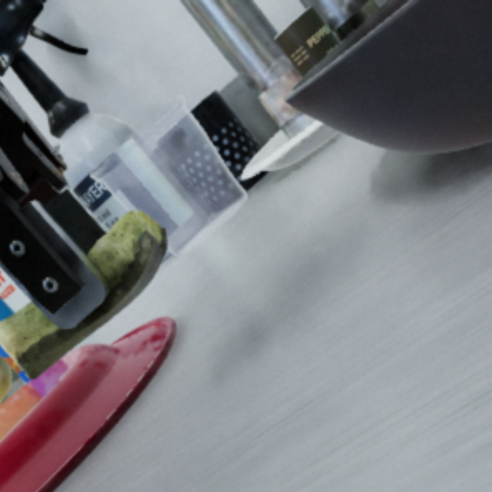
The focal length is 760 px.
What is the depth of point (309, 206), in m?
0.43
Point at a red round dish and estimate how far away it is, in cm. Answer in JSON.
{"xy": [7, 444], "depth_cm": 34.7}
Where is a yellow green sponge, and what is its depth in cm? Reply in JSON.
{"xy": [30, 328], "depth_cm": 24.6}
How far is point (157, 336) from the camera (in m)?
0.41
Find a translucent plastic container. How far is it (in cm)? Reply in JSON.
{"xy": [168, 150], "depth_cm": 66.3}
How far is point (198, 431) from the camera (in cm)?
24.1
